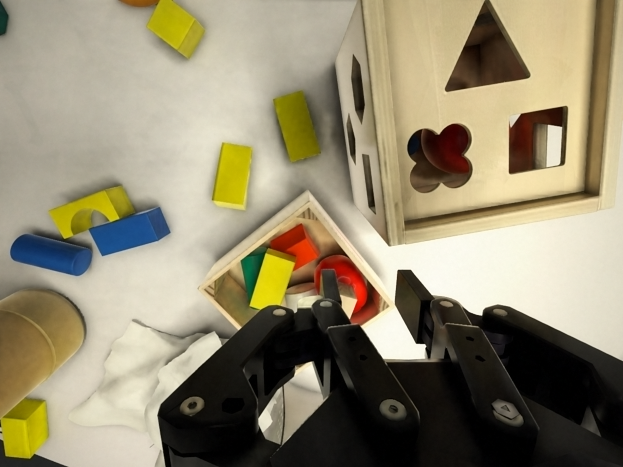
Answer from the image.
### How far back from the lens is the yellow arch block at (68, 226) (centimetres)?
about 30.1cm

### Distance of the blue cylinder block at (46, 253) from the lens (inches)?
about 12.2in

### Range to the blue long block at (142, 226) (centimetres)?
about 30.3cm

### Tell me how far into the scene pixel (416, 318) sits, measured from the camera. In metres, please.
about 0.138m

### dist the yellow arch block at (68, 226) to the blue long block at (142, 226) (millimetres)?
about 70mm

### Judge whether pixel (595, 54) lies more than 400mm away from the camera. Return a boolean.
false

